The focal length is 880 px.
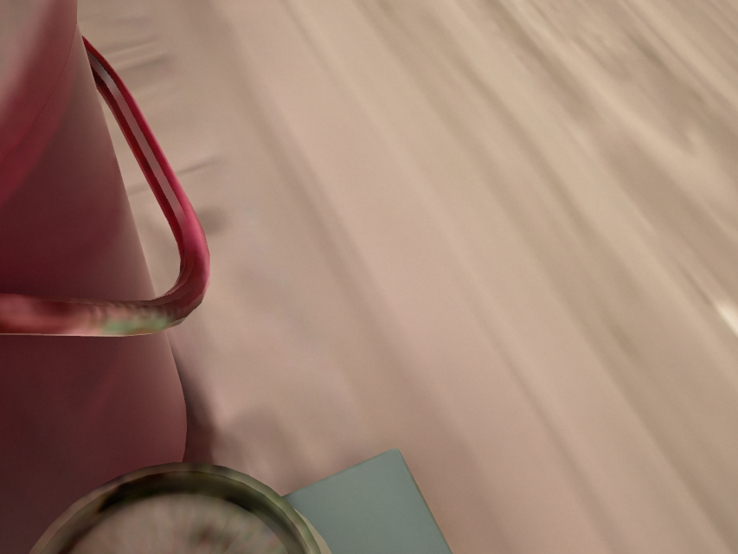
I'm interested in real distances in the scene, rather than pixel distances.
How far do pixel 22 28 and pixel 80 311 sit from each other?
51 mm

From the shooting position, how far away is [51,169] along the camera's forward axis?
0.529 feet

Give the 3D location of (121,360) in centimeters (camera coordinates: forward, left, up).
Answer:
(21.9, 6.1, -2.1)

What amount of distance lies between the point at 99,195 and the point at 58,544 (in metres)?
0.073

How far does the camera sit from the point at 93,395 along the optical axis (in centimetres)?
20.9

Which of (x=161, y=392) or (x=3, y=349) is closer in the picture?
(x=3, y=349)

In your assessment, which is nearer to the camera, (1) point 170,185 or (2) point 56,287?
(2) point 56,287

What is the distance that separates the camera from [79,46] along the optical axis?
0.569 feet

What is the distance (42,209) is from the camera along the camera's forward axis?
0.162m

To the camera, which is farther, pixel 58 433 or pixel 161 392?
pixel 161 392

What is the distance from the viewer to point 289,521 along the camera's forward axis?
148 millimetres

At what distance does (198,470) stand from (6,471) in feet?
0.225

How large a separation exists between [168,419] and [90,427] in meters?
0.057

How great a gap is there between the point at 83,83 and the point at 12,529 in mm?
113

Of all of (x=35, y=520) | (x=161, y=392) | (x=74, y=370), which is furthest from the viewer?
(x=161, y=392)

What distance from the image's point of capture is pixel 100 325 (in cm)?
16.7

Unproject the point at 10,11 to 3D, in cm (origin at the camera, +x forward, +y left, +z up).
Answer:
(13.4, 5.4, 4.0)

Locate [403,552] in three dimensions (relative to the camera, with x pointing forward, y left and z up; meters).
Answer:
(0.260, -0.010, -0.081)

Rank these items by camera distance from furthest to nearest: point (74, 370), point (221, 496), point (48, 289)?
point (74, 370), point (48, 289), point (221, 496)

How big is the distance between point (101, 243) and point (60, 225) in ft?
0.072

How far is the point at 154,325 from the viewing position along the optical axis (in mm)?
179

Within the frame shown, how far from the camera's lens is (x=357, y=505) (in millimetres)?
268

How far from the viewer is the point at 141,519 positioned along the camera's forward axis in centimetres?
15.0
